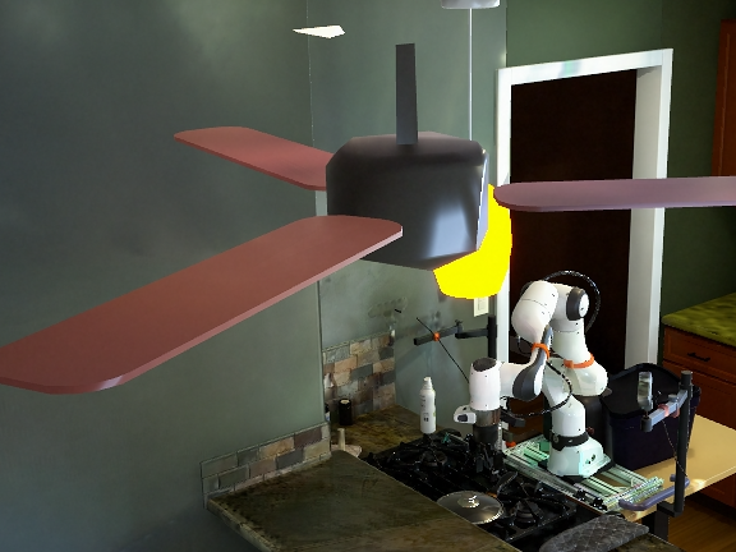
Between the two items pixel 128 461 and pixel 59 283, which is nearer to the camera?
pixel 59 283

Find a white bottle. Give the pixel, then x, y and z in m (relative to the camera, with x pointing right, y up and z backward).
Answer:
(424,403), at (0.199, -0.445, -3.908)

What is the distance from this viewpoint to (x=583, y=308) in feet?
11.218

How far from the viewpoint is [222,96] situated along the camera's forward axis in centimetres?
292.6

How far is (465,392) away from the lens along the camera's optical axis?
4431mm

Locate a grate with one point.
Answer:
(505, 521)

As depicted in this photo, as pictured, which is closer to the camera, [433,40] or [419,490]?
[419,490]

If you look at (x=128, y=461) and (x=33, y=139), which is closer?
(x=33, y=139)

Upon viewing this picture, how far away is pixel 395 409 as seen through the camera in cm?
415.3

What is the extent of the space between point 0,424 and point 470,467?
1533 millimetres

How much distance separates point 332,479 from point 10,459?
3.016 feet

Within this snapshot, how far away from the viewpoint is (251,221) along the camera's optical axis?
3.061 meters

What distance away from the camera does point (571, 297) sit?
340.7 centimetres

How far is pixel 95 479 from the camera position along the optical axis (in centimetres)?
295.8

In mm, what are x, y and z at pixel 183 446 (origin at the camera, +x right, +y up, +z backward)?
(-508, -469, -3095)

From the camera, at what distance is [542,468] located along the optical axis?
379.6 cm

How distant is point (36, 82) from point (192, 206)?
517 mm

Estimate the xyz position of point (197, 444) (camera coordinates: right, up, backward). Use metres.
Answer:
(-0.473, -0.466, -3.120)

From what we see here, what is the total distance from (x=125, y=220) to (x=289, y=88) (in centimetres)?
57.5
